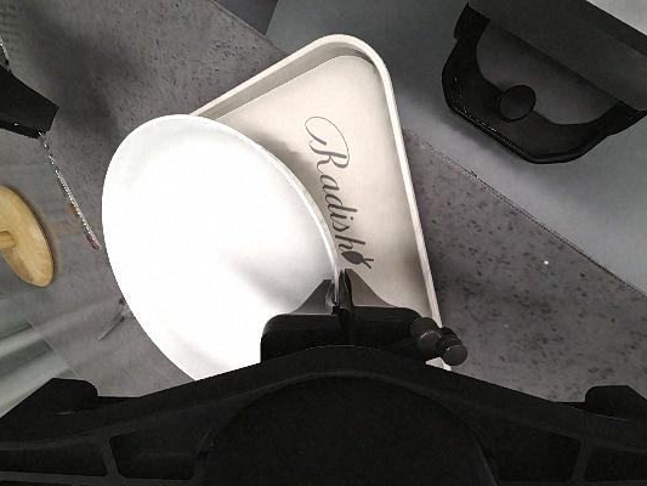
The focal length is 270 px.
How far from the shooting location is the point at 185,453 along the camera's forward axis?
0.214 ft

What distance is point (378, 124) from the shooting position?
156 millimetres

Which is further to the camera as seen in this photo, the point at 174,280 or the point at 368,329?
the point at 174,280

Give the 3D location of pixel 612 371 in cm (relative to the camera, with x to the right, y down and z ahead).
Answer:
(15.7, 6.9, 14.0)

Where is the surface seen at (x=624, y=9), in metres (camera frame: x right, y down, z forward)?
(0.192, -0.148, 0.163)

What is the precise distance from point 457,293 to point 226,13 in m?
0.233

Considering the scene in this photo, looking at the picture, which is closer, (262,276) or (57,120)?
(262,276)

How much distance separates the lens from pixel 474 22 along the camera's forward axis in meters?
0.562

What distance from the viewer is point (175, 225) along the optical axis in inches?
7.59

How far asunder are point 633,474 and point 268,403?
8.2 centimetres

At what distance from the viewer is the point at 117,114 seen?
0.256 meters

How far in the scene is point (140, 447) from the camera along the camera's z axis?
0.065m

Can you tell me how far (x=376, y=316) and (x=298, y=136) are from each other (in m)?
0.144

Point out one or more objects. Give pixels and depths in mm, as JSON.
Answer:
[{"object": "wooden mug tree", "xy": [33, 244], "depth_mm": 388}]

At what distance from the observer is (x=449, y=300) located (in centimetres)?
16.8

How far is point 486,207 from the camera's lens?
14.5cm

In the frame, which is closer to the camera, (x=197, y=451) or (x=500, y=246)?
(x=197, y=451)

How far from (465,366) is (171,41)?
1.017 feet
